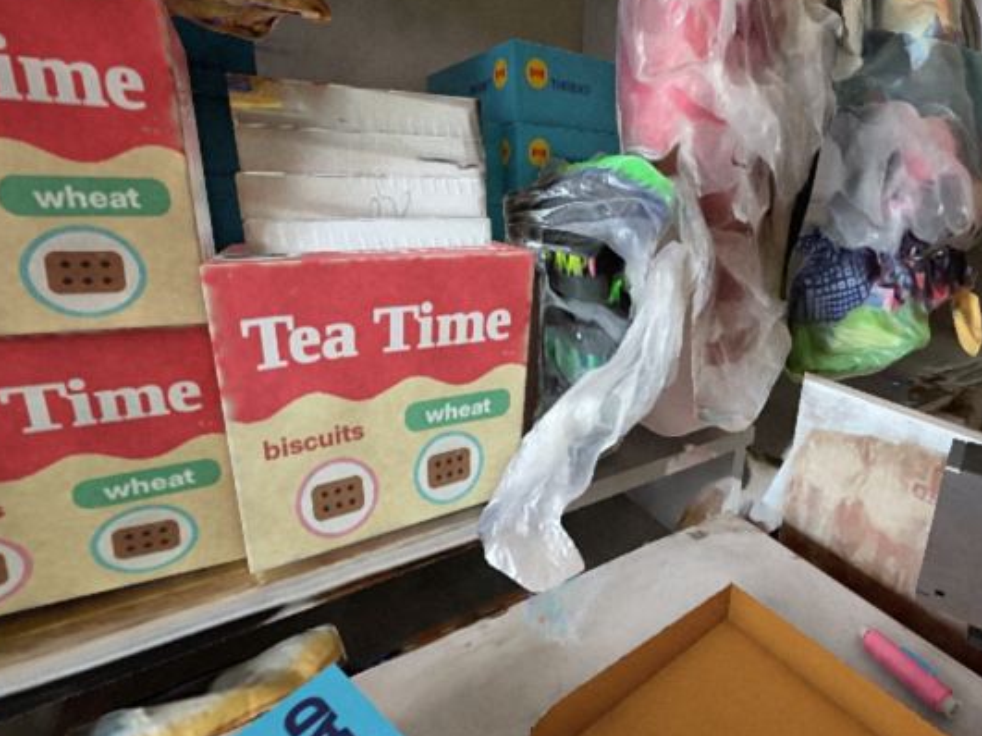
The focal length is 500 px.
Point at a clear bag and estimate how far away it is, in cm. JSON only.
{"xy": [572, 226], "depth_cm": 34.7}
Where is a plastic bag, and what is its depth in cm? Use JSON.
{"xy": [833, 307], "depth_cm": 52.0}
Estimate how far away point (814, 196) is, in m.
0.492
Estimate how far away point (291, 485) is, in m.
0.289
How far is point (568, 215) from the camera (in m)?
0.348
